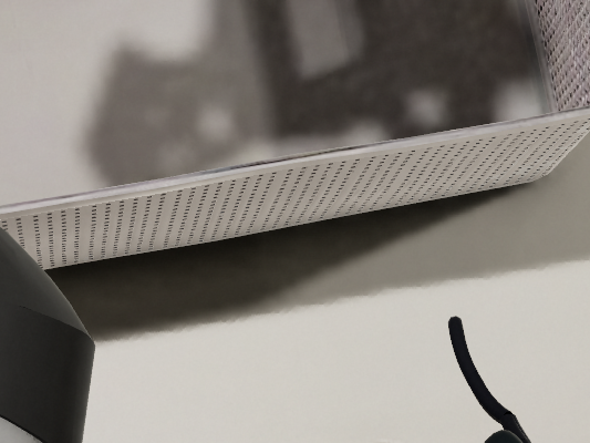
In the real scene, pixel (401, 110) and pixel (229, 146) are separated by 0.078 m, point to point.
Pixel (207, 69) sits 1.026 m from the camera.
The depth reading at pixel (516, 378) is 1.003 m.
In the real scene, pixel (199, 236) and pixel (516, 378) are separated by 0.150 m, point to point.
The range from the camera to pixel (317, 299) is 1.005 m.
